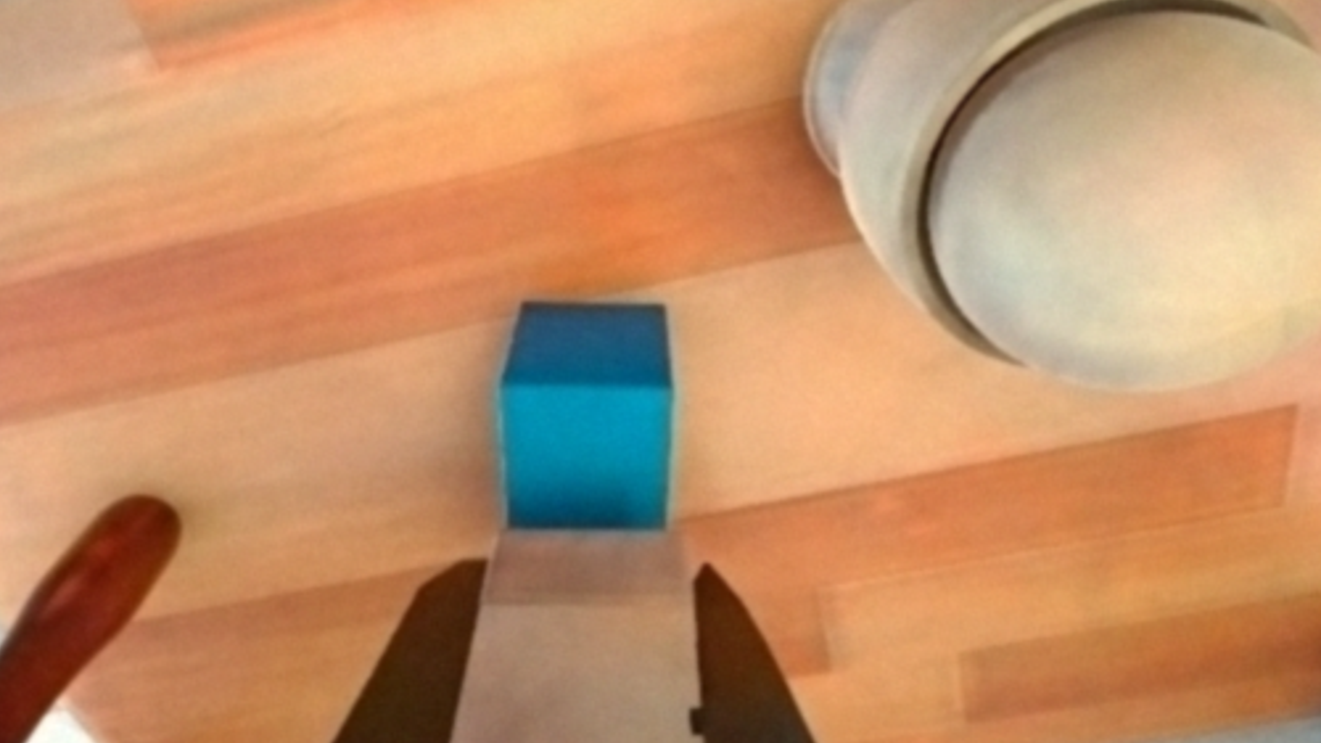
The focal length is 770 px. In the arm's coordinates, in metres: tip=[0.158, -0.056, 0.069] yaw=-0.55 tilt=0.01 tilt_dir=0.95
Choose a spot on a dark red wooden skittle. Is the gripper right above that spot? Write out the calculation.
Dark red wooden skittle: pixel (72, 635)
Spot straight below the gripper: (595, 521)
Error right in the picture ≈ -0.097 m
Error up in the picture ≈ -0.023 m
Picture right, in the arm's axes = (cos(yaw), sin(yaw)) = (cos(-0.55), sin(-0.55)) = (0.853, -0.523)
Picture up, in the arm's axes = (-sin(yaw), cos(yaw)) = (0.523, 0.853)
Move = error right * picture right + error up * picture up = -0.097 * (0.853, -0.523) + (-0.023) * (0.523, 0.853) = (-0.095, 0.031) m
Goal = tip + move = (0.158, -0.056) + (-0.095, 0.031) = (0.063, -0.025) m
Distance to move = sqrt((-0.095)^2 + 0.031^2) = 0.100 m
Lined up (within 0.02 m)? 0.100 >= 0.02, so no
